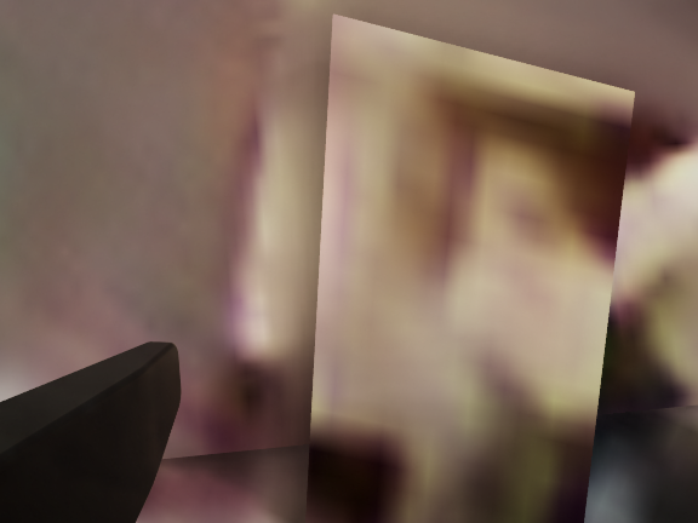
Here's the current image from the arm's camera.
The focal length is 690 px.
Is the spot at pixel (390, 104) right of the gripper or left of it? left
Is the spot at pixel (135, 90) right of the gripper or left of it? left
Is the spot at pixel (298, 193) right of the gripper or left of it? left
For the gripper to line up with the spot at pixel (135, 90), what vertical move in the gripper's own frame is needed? up 38mm
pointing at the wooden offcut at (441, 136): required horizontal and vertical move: left 1mm, then up 31mm
